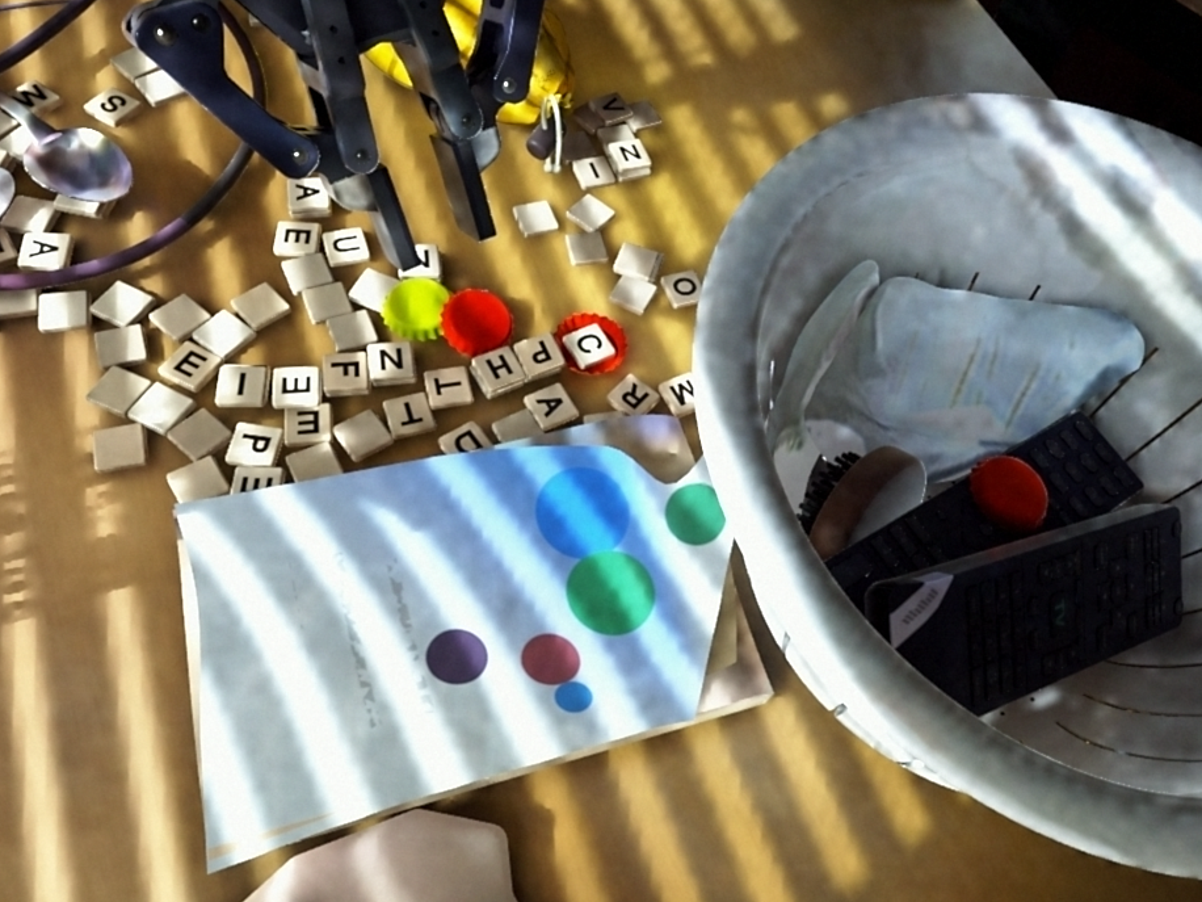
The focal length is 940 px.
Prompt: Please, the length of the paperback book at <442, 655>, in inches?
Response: 7.7 in.

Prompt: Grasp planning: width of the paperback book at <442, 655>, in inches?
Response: 4.8 in.

